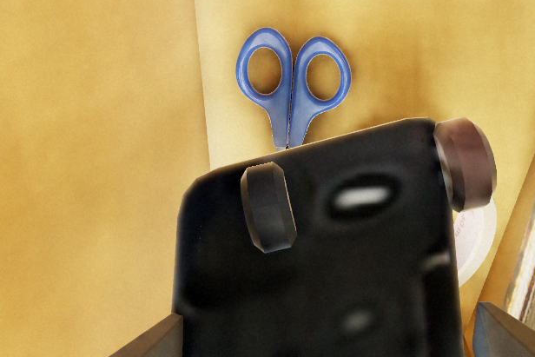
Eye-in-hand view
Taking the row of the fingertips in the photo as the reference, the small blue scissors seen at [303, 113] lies above it.
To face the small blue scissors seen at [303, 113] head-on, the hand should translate 1.4 centimetres left and 1.8 centimetres up.
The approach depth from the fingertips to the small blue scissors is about 12.0 centimetres.
